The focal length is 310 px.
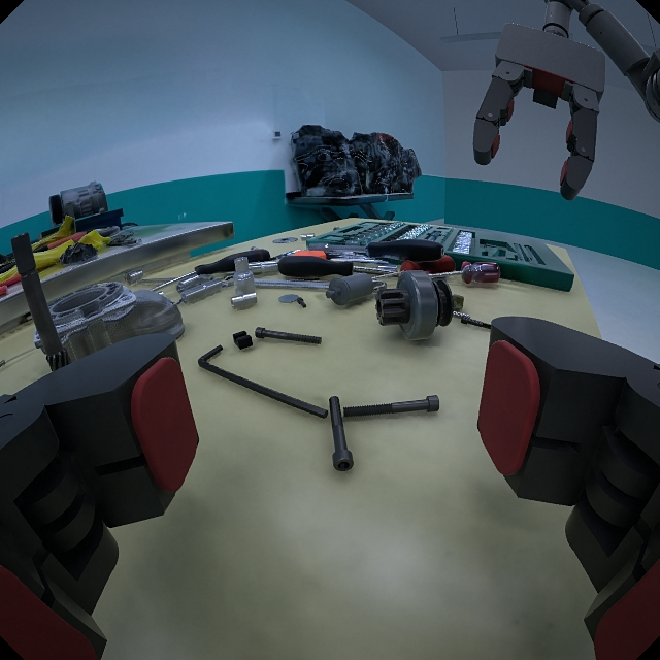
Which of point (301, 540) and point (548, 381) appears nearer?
point (548, 381)

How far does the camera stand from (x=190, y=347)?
227 millimetres

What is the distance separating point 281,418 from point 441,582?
0.109 meters

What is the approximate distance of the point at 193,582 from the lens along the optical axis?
7.5 centimetres

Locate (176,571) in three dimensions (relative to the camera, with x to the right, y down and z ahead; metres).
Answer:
(-0.055, 0.087, 0.078)

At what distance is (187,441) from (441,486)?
0.099m

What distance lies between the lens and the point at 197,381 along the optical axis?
0.612 ft

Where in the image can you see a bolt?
[338,460]

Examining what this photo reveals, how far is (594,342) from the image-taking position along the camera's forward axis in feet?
0.211

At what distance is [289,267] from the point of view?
35.2 centimetres

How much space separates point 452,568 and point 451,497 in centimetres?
3.2

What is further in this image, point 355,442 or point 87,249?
point 87,249

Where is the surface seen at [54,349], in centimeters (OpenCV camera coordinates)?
(-15.7, 1.1, 12.7)

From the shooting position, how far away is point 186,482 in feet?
0.383

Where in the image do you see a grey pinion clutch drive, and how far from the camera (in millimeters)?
(406, 305), 202 millimeters

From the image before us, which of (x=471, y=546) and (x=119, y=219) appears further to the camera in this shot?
(x=119, y=219)

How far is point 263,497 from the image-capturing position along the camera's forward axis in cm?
11.2

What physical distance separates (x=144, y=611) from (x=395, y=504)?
10.4cm

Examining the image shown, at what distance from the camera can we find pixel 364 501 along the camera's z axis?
109mm
